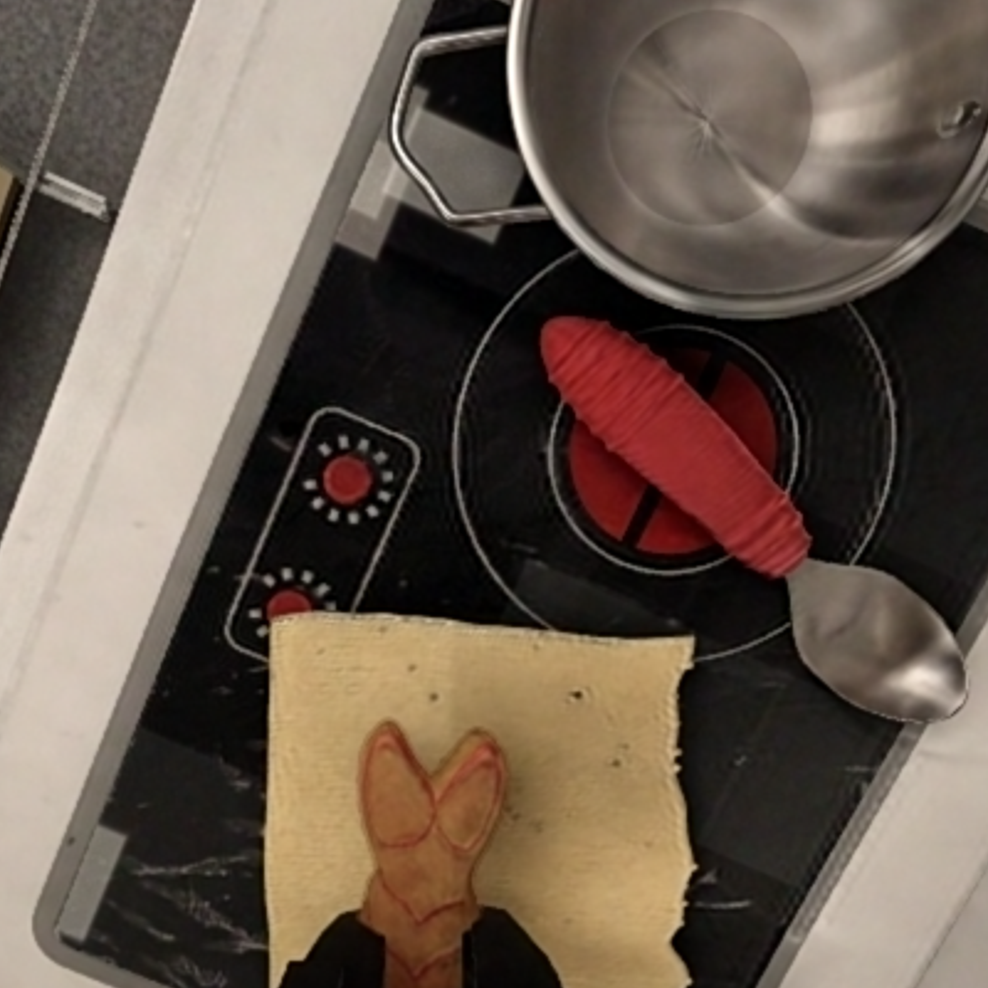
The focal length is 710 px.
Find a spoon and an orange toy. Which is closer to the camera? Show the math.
Spoon: pixel (897, 648), depth: about 17.7 cm
Orange toy: pixel (443, 902), depth: about 14.6 cm
Compare the depths: 14.6 < 17.7
Answer: orange toy
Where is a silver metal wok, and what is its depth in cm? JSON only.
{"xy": [855, 72], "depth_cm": 15.9}
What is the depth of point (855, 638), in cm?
17.9
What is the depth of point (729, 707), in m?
0.183
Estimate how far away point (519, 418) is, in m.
0.174
